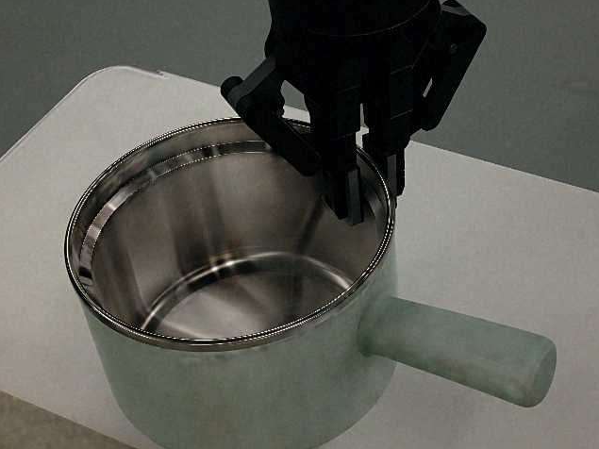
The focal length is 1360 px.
Say the depth of point (26, 259). Measure in cm. Return JSON.
Answer:
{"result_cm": 90.5}
Report the depth value at point (283, 340). Measure in cm. Return JSON.
Answer:
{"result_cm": 59.5}
Relative to the camera, is point (487, 56) nearer than point (265, 191)? Return JSON.
Answer:
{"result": false}
Which sits in front relative to the camera, point (494, 80) or point (385, 223)? Return JSON.
Answer:
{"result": "point (385, 223)"}
camera to point (192, 293) distance pls
Measure in cm. Return JSON.
Answer:
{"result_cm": 74.5}
Find the distance between point (487, 56) and point (283, 340). Measure in cm. Return JSON.
Answer:
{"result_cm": 175.0}
What is the true 3D distance from point (265, 191) to point (385, 223)? Measure in cm. Return JSON.
Answer:
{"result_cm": 9.6}
